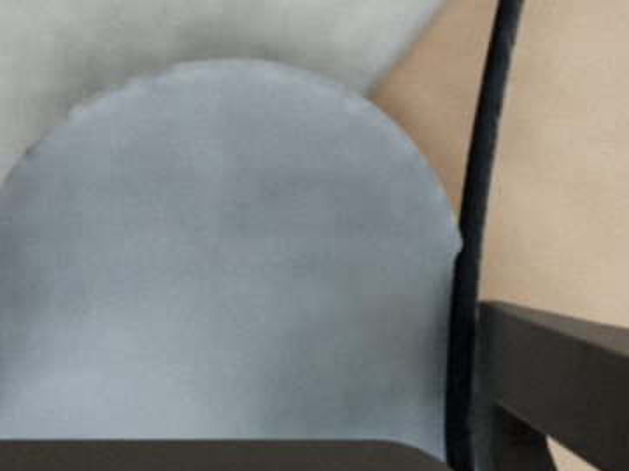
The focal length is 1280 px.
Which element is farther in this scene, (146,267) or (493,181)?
(493,181)

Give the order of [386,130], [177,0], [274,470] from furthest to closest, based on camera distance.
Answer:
[177,0] → [386,130] → [274,470]

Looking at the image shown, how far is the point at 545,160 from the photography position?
183 mm

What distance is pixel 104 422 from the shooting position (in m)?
0.148

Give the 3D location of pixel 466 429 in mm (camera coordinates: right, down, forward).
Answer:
(16, 21, 139)

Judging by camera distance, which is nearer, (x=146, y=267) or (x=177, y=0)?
(x=146, y=267)

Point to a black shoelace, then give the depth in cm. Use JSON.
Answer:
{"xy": [454, 410], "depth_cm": 13.8}

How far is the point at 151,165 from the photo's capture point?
13.4cm

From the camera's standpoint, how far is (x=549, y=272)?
190mm

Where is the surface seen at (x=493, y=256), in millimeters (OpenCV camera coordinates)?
(26, 3, 189)

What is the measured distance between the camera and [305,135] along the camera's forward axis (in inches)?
5.21

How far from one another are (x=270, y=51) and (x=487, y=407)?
0.199 ft

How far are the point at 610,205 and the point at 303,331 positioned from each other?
0.207ft

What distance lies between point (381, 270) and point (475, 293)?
0.011m

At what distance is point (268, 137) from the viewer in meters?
0.132

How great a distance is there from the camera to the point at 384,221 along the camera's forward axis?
0.137m

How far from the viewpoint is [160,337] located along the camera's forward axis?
14.3cm
